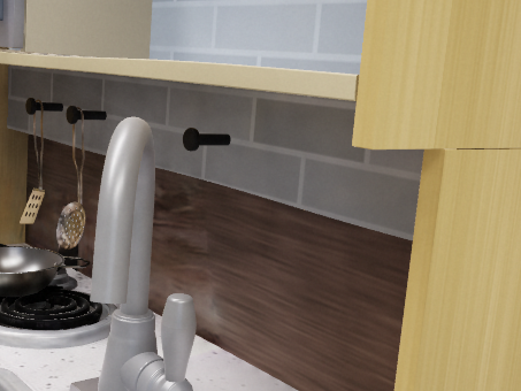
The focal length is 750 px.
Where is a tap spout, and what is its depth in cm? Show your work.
Pixel: (132, 185)
Opposite edges: (119, 303), (130, 117)
Span in the image = √((130 - 119)² + (303 - 117)²) = 186 px
Actual span ≈ 10.4 cm
Depth = focal length · actual span / span in the image = 750 · 10.4 / 186 = 41.9 cm
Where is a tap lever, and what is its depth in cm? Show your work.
Pixel: (179, 351)
Opposite edges: (178, 293), (178, 381)
Span in the image = 381 - 293 = 88 px
Actual span ≈ 5.5 cm
Depth = focal length · actual span / span in the image = 750 · 5.5 / 88 = 46.9 cm
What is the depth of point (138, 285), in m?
0.491
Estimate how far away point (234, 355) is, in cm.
63.9
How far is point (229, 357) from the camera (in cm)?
63.6
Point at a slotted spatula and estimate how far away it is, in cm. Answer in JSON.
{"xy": [29, 211], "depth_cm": 80.4}
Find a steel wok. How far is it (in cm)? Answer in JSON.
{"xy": [20, 274], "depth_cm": 65.8}
